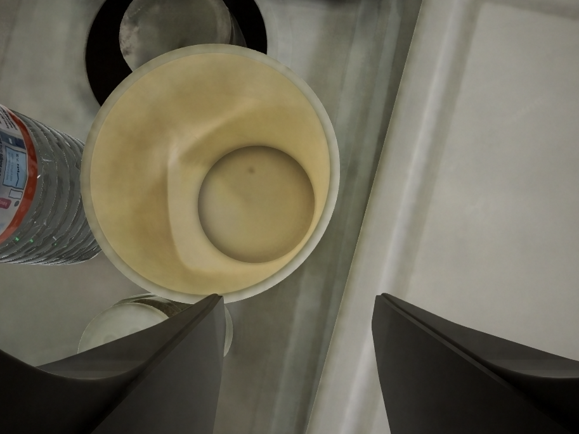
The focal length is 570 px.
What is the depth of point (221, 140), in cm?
27.9
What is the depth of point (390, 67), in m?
0.28
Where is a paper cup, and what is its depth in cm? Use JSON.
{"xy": [180, 211], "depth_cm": 27.1}
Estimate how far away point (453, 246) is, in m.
0.22
